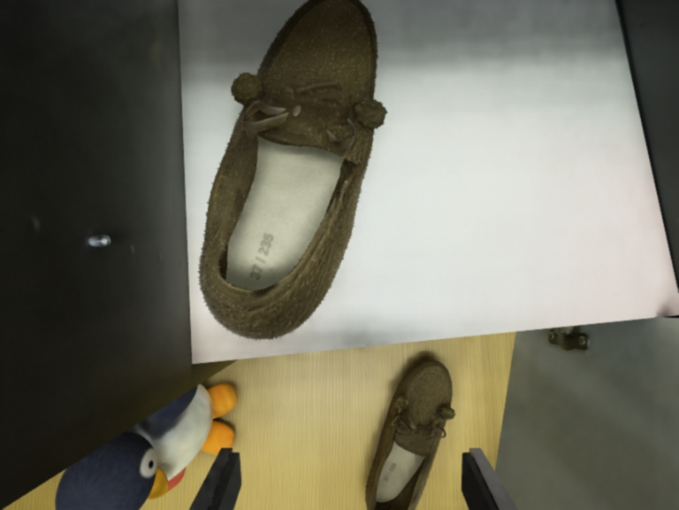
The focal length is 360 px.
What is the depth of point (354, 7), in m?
0.242
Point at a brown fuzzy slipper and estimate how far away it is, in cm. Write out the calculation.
Pixel: (278, 243)
Endpoints: (224, 153), (362, 182)
Size in pixels = √((362 - 224)² + (182 - 153)²) = 141 px
Actual size ≈ 8.7 cm
Distance = focal length × actual size / size in pixels = 360 × 8.7 / 141 = 22.2 cm
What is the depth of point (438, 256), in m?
0.275
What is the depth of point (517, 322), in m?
0.269
